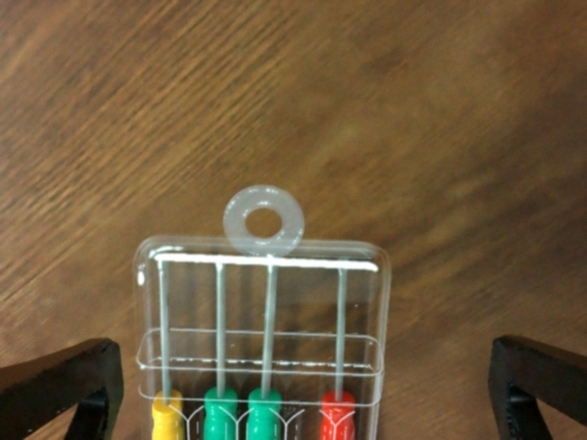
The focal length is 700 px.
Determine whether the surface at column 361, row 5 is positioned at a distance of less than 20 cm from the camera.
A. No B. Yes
B.
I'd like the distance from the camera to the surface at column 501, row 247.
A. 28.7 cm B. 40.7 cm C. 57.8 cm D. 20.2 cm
D.
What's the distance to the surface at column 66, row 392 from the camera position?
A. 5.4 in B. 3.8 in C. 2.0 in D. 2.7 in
A.
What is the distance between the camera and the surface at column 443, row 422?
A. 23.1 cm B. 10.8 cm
A.
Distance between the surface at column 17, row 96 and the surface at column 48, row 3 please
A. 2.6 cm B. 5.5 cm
A.
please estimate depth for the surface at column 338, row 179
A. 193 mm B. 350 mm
A.
